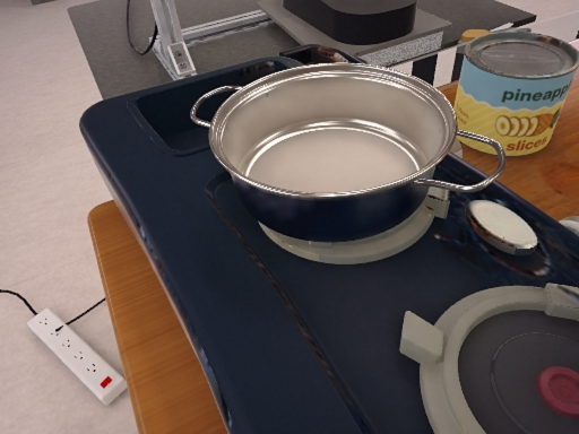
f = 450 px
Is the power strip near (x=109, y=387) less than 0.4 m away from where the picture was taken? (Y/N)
N
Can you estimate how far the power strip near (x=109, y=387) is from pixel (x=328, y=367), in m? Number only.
0.873
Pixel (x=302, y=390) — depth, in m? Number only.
0.142
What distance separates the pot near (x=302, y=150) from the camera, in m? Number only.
0.221
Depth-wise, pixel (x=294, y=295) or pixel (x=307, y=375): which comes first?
pixel (x=307, y=375)
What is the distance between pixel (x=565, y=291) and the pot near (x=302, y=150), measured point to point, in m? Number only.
0.126
